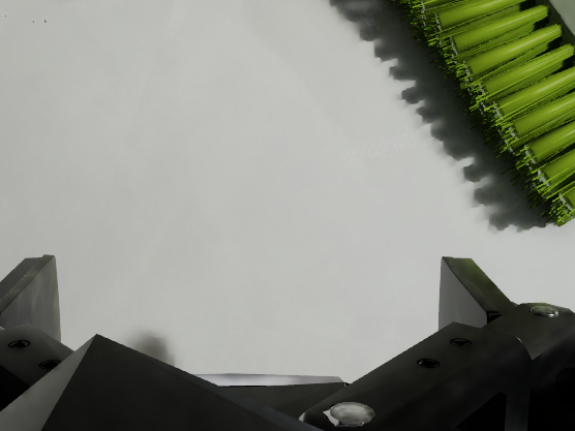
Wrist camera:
Kindly provide the distance between the spot at pixel (56,97) and the spot at pixel (255,417). (Unit: inches)
~11.6 inches
Estimate the real-world distance between the spot at pixel (63,279) and the spot at pixel (214,56). (Unit: inches)
~4.3 inches
Let me check the distance from the spot at pixel (237,132) to the spot at pixel (462,253). (Unit: inches)
~3.9 inches
Can you tell how far the spot at pixel (255,417) is from the camera? (Unit: inches)
~2.5 inches
Need depth of the spot at pixel (31,141) from the camera. (Unit: inches)
~13.0 inches
How far does the spot at pixel (63,279) lie from the point of view of this shot? (Unit: inches)
~12.3 inches
